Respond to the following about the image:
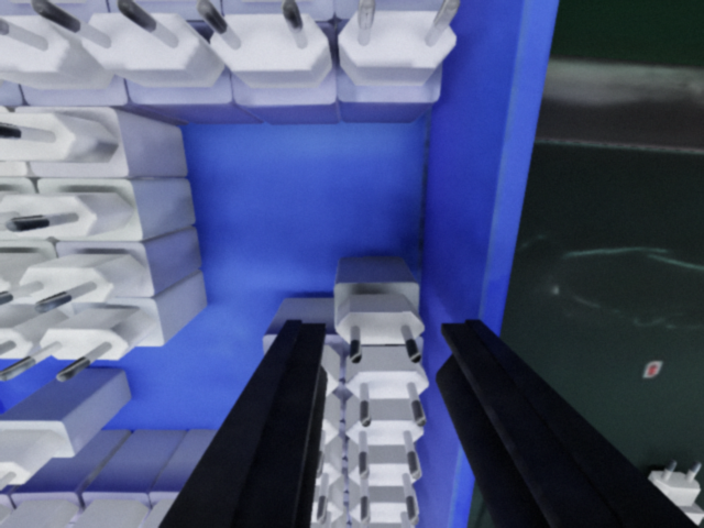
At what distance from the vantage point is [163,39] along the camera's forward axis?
0.078m

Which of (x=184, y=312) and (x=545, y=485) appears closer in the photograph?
(x=545, y=485)

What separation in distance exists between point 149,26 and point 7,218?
3.11 inches

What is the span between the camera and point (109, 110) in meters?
0.104

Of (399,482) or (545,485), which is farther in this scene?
(399,482)

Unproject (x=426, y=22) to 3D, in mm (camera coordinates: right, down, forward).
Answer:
(21, -69, 82)

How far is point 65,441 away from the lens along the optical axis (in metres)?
0.149

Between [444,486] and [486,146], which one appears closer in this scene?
[486,146]

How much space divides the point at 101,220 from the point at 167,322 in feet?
0.180

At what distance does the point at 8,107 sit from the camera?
106 millimetres

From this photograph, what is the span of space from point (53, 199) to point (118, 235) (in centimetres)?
2.4

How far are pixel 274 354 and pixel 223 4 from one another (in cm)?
11.3

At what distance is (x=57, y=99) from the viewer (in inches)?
4.06

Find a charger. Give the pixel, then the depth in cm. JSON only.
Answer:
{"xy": [382, 294], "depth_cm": 12.5}

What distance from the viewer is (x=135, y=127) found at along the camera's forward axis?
11.4cm

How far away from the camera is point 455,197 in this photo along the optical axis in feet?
0.386

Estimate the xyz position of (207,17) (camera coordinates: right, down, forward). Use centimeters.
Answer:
(-3.3, -5.7, 6.6)

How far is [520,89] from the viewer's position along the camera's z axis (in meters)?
0.080
